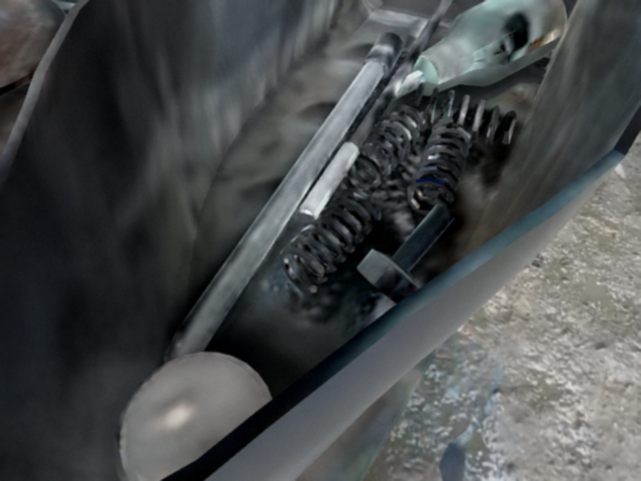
Given 50mm, is the dark grey metal component at column 387, row 277 nearer the camera than that? Answer: No.
In terms of depth, which comes first from the camera: the socket wrench at column 198, row 325 or the surface at column 324, row 161? Answer: The socket wrench at column 198, row 325.
What distance separates the metal rod at column 330, row 181 from the camera? In mm, please. Answer: 150mm.
Work out how far the surface at column 120, row 113 is from the camera's viewpoint. In mm, please. Answer: 115mm.
